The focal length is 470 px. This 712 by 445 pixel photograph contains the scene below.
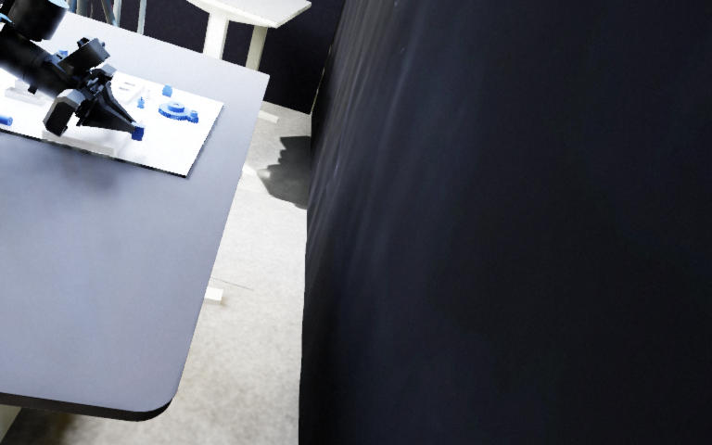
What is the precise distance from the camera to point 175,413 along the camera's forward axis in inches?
53.58

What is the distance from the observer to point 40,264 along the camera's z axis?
0.521m

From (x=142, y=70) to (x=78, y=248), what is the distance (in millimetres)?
698

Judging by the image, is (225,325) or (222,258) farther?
(222,258)

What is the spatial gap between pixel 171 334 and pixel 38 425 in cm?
102.6

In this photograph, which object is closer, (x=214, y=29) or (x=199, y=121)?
(x=199, y=121)

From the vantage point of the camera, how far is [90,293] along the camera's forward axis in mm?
511

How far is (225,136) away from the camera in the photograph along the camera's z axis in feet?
3.150

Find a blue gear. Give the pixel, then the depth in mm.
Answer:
[180, 109], 940 mm

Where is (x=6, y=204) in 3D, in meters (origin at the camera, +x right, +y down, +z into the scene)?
(-0.433, -0.022, 0.584)

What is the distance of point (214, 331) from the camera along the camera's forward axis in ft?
5.453

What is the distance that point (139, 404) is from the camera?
0.424 m

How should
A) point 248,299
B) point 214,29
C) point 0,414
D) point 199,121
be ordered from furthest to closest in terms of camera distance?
1. point 214,29
2. point 248,299
3. point 0,414
4. point 199,121

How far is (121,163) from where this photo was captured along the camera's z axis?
0.748 metres

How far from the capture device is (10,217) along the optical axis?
56.7 centimetres

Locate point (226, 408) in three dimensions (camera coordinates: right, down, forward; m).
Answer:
(-0.393, 0.565, 1.427)

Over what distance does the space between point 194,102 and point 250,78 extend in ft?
1.124

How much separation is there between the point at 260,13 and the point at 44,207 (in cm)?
190.6
